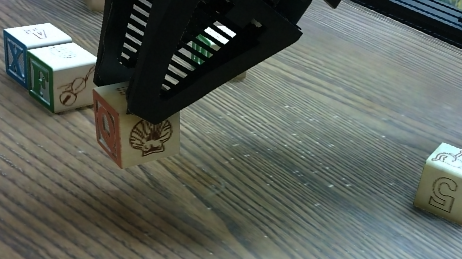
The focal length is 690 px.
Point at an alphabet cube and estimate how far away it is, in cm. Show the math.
Pixel: (72, 78)
Opposite edges: (60, 45), (64, 110)
Apparent size = sqrt((64 - 60)^2 + (110 - 45)^2) = 65 px
Real size ≈ 4.1 cm
Distance from the camera = focal length * real size / apparent size = 690 * 4.1 / 65 = 43.5 cm
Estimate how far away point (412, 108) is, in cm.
50.1
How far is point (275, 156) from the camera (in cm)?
40.9
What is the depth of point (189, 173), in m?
0.38
